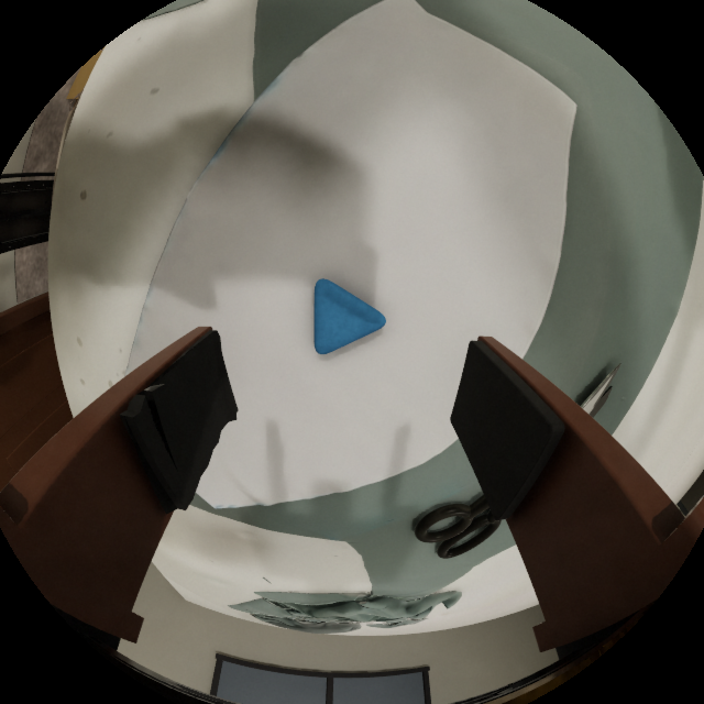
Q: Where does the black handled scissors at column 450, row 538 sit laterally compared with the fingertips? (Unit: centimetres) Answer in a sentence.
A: Laterally, the black handled scissors at column 450, row 538 lies away from the gripper tips by 9.2 centimetres right.
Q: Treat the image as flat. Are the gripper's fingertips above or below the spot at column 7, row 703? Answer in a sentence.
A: The gripper's fingertips appear above the spot at column 7, row 703 in the image.
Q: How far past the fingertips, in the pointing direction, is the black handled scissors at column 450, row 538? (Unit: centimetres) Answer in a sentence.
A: Along where the gripper points, the separation between its tips and the black handled scissors at column 450, row 538 is 4.8 centimetres.
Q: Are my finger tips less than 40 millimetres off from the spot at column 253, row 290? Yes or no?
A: No.
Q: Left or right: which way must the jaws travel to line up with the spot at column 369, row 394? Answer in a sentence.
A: From the hand's current position, the spot at column 369, row 394 is to the right.
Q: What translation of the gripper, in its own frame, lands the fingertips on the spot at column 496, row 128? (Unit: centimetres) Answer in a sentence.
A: The fingertips will meet the spot at column 496, row 128 after a gripper-frame move of 6.7 centimetres right, 9.2 centimetres up and 5.2 centimetres forward.
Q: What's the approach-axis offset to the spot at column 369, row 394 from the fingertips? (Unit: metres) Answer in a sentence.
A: Projected onto the approach axis, the distance from the fingertips to the spot at column 369, row 394 comes to 0.054 metres.
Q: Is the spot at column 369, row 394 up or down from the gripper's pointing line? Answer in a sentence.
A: In the gripper's frame, the vertical direction toward the spot at column 369, row 394 is down.
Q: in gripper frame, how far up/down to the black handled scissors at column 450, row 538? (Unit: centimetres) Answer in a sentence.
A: For the arm to point straight at the black handled scissors at column 450, row 538, its up/down shift in gripper coordinates is 20.0 centimetres down.
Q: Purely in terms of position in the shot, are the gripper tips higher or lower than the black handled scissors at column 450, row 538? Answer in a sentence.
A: The gripper tips are higher in the shot.
